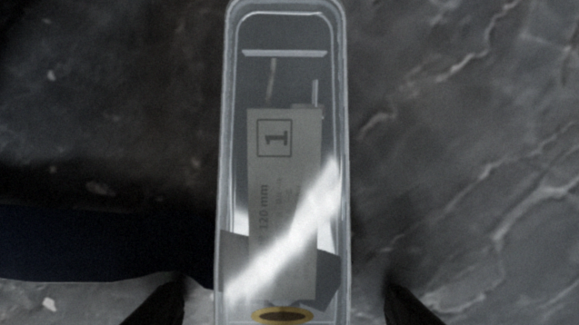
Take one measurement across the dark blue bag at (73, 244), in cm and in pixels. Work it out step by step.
Real size ≈ 2.2 cm
Opposite edges: (73, 208), (73, 283)
Apparent size = 283 − 208 = 75 px
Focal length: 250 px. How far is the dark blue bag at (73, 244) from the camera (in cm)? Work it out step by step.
Distance from the camera = focal length × real size / apparent size = 250 × 2.2 / 75 = 7.3 cm
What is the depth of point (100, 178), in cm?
8.4
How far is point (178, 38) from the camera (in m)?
0.077
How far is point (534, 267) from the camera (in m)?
0.092
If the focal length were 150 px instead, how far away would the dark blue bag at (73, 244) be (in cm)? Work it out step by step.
Distance from the camera = focal length × real size / apparent size = 150 × 2.2 / 75 = 4.4 cm
